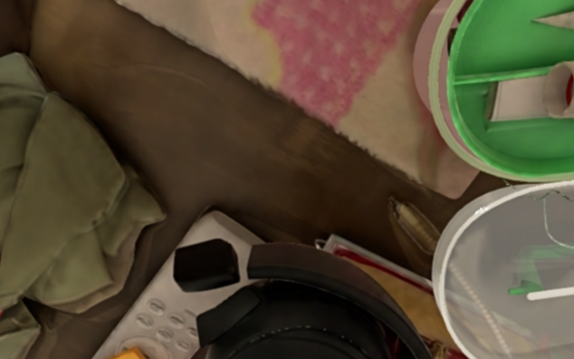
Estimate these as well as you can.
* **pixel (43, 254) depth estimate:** 20.6 cm.
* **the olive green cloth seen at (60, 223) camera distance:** 20.2 cm.
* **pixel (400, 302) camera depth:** 19.8 cm.
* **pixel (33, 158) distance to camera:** 20.1 cm.
